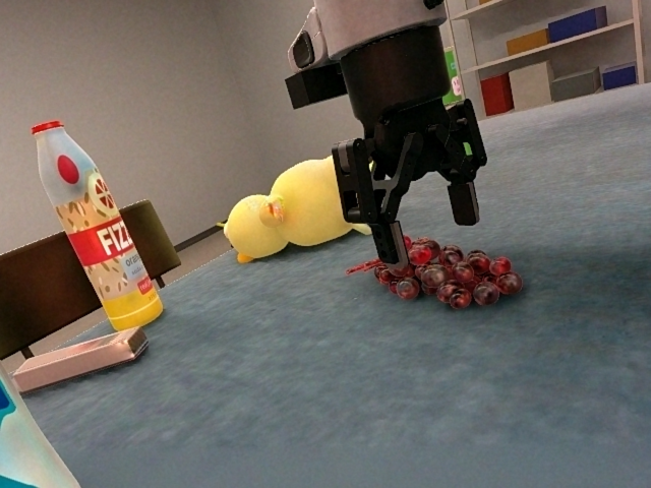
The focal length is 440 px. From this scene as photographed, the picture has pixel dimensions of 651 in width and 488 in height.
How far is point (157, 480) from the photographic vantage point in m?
0.249

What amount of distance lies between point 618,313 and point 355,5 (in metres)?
0.252

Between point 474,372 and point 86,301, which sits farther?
point 86,301

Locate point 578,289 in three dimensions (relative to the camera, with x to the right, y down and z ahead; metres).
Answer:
(0.174, 0.031, 0.303)

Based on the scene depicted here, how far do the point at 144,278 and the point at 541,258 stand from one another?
1.321 ft

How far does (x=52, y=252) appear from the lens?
135.3 cm

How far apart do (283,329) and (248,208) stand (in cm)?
24.6

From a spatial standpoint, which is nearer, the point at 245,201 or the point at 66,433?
the point at 66,433

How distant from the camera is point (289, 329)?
1.235ft

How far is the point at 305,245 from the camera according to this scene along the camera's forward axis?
23.18 inches

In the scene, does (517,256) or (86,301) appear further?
(86,301)

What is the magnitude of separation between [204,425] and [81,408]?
5.49 inches

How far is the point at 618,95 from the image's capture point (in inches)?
38.04

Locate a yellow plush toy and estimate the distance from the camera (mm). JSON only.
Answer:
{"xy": [306, 208], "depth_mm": 544}

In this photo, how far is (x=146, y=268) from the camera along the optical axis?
1.554 m

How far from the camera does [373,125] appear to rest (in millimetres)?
316

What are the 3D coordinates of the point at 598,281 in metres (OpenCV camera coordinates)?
(0.189, 0.026, 0.305)

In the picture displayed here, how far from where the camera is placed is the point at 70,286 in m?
1.376
